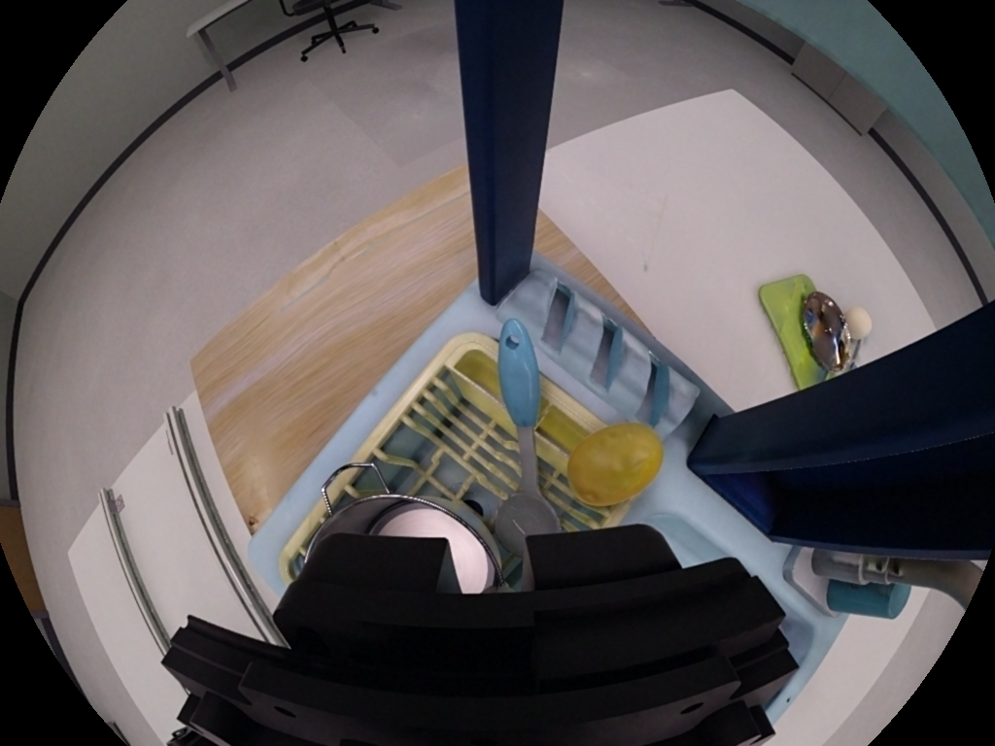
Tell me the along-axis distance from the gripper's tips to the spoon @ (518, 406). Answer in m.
About 0.051 m, forward only.

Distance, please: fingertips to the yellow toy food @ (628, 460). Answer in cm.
Roughly 8.2 cm.

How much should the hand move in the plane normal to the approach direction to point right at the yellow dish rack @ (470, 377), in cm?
The gripper should go 1.5 cm left and 6.7 cm up.

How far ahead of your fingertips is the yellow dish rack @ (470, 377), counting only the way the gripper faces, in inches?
Approx. 4.2 in.

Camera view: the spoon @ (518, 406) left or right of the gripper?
I'd say right.

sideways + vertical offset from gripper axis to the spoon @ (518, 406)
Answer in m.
The in-plane displacement from the gripper axis to the spoon @ (518, 406) amounts to 0.010 m right and 0.069 m up.

